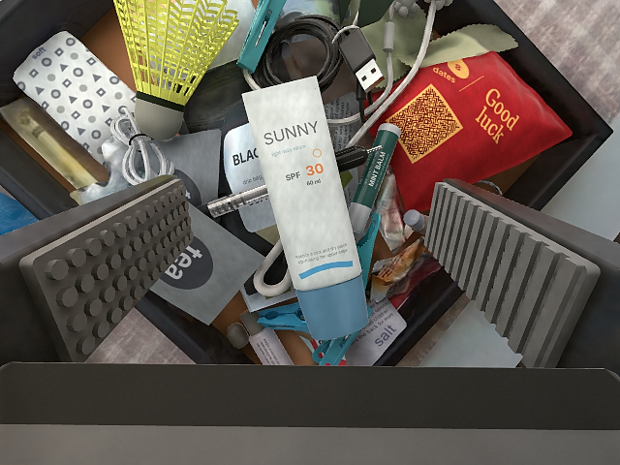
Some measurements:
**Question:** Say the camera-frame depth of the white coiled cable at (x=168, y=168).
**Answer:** 18.3 cm

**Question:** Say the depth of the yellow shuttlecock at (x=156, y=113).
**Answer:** 16.4 cm

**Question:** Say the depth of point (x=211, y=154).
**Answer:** 18.0 cm

